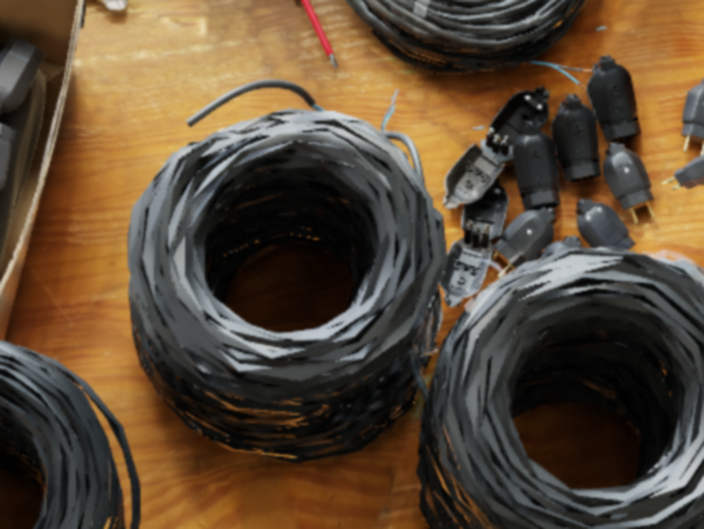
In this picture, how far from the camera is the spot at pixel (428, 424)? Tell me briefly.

Its depth is about 2.33 m.

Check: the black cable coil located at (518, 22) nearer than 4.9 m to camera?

yep

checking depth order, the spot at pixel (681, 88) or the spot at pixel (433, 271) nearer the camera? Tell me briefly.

The spot at pixel (433, 271) is nearer the lens.

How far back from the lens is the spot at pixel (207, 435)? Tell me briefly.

About 2.50 m.

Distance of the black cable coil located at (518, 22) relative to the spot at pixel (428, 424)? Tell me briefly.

Around 0.51 m, point to point.

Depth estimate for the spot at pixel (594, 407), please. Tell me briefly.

Around 2.59 m.

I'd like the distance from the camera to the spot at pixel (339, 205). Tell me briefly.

The camera is 2.44 m from the spot at pixel (339, 205).

